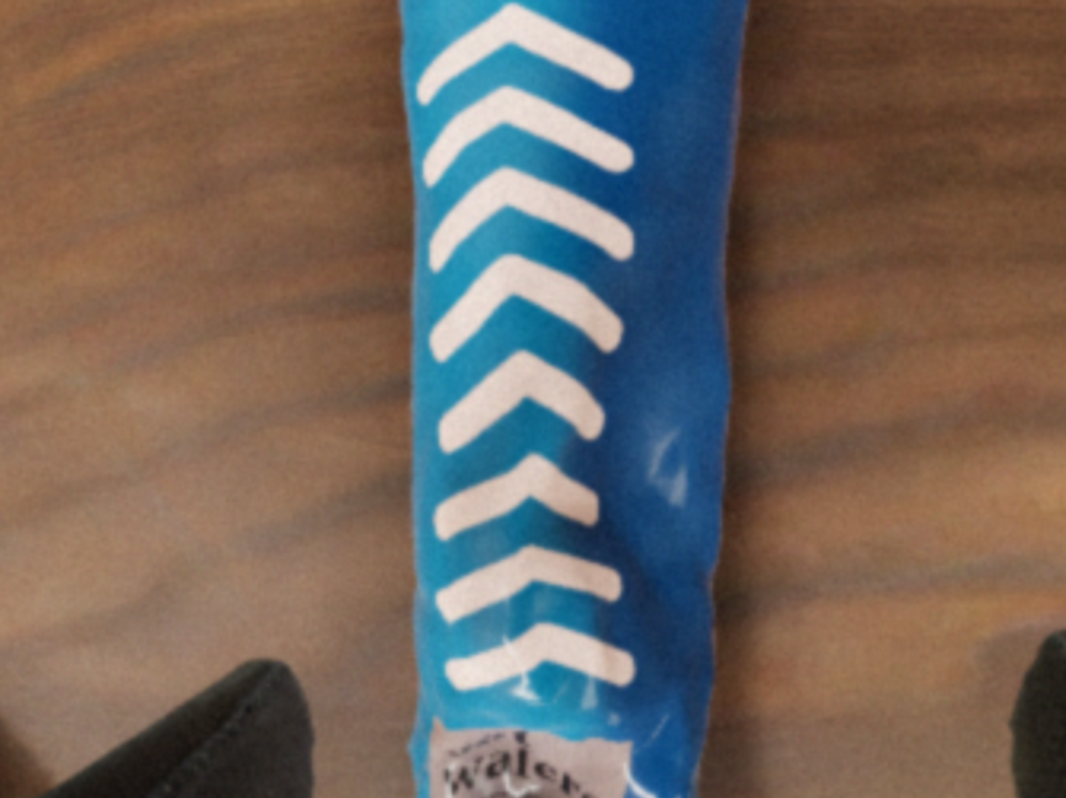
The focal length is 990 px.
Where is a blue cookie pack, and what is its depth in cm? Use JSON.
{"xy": [529, 376], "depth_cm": 10.8}
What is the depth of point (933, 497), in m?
0.148
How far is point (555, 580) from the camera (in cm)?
10.7
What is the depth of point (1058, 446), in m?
0.147
